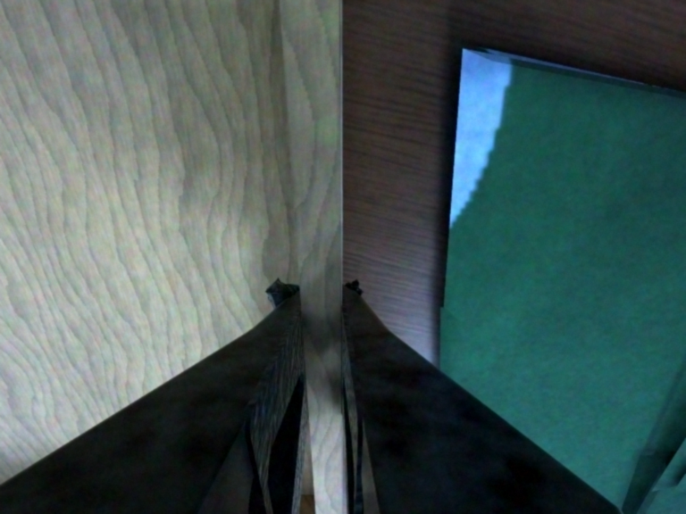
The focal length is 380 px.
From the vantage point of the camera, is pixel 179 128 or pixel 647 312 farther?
pixel 647 312

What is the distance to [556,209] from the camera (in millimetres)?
97

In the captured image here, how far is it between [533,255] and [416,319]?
0.04 meters

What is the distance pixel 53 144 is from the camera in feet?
0.31

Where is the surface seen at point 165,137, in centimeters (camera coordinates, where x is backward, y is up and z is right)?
(-9.3, 2.9, -4.3)

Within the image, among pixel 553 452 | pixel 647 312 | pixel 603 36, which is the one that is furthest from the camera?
pixel 553 452

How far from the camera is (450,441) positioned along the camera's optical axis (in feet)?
0.12

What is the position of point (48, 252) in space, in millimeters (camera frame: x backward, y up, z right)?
(-110, 1, -85)

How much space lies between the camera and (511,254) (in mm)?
104

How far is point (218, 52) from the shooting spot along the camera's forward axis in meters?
0.08

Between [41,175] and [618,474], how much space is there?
227mm

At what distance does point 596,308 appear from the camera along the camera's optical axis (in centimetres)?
11.3

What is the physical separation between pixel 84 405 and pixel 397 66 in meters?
0.16

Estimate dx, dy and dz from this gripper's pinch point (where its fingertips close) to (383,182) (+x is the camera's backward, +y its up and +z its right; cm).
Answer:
(0.0, 3.3, 1.5)

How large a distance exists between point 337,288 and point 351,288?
21 mm

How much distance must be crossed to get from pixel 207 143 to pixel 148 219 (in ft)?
0.09

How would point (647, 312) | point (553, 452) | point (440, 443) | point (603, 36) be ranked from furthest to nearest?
1. point (553, 452)
2. point (647, 312)
3. point (603, 36)
4. point (440, 443)

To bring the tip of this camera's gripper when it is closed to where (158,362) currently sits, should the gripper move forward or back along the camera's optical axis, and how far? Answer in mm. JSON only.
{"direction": "forward", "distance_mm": 29}

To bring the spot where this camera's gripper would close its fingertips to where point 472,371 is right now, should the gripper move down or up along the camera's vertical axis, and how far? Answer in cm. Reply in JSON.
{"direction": "down", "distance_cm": 2.6}

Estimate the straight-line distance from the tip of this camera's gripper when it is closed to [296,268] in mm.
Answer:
16

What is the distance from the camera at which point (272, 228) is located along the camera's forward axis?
0.347 ft

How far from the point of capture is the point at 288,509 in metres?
0.07

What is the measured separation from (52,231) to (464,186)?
11.3cm

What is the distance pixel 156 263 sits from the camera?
0.11 m

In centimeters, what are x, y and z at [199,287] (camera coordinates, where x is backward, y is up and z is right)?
(-11.6, -0.9, -4.4)

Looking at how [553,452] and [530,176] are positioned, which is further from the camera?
[553,452]

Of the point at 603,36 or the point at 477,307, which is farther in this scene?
the point at 477,307
